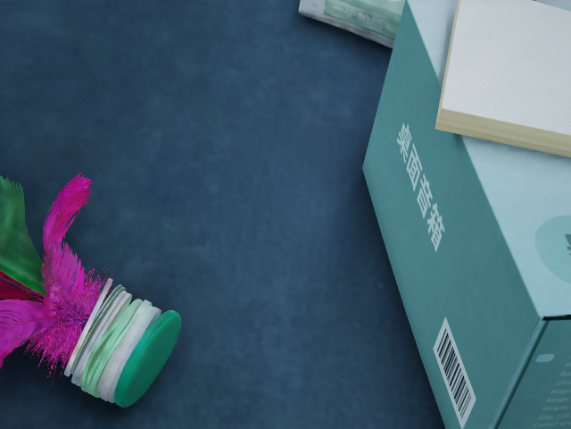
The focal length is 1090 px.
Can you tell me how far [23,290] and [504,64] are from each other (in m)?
0.19

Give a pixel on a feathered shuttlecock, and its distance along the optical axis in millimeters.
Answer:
(105,339), 374 millimeters

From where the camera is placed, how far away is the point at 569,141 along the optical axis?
1.224ft

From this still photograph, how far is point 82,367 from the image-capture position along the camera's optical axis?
0.38m

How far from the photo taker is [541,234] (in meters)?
0.35

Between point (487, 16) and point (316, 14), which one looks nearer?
point (487, 16)

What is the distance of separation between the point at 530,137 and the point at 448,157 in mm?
32

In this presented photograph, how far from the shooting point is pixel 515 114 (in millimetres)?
375

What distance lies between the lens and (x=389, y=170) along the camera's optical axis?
0.46m

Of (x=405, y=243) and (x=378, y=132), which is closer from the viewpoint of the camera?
(x=405, y=243)

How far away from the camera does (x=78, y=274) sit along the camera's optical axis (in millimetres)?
391

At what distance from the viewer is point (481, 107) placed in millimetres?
375

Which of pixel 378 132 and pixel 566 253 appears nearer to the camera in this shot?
pixel 566 253

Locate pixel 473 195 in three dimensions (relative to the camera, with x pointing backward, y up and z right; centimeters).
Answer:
(-37.2, 0.7, 6.4)

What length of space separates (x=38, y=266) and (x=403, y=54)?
166 mm

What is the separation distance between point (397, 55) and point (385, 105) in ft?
0.09

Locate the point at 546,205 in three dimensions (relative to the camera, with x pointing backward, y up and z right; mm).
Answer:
(-361, 3, 87)

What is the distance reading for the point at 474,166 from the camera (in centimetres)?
37.0
